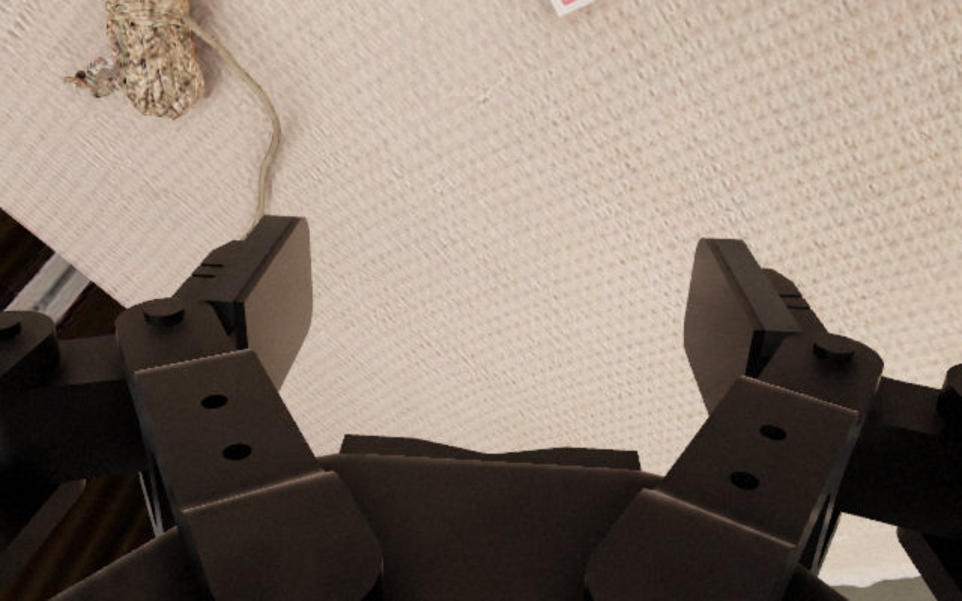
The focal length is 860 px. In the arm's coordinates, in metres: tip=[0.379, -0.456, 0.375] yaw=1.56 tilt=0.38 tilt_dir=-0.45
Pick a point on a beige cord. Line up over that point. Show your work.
Beige cord: pixel (194, 27)
Where the gripper would land: above the picture
Gap right in the picture ≈ -0.207 m
Gap up in the picture ≈ -0.112 m
Picture right, in the arm's axes = (cos(yaw), sin(yaw)) = (cos(1.56), sin(1.56)) = (0.011, 1.000)
Picture up, in the arm's axes = (-sin(yaw), cos(yaw)) = (-1.000, 0.011)
Move = gap right * picture right + gap up * picture up = -0.207 * (0.011, 1.000) + (-0.112) * (-1.000, 0.011) = (0.110, -0.208) m
Target = tip + move = (0.379, -0.456) + (0.110, -0.208) = (0.489, -0.664) m
Length of the move = sqrt(0.110^2 + (-0.208)^2) = 0.235 m
Lined up to begin with (within 0.02 m)? 0.235 >= 0.02, so no
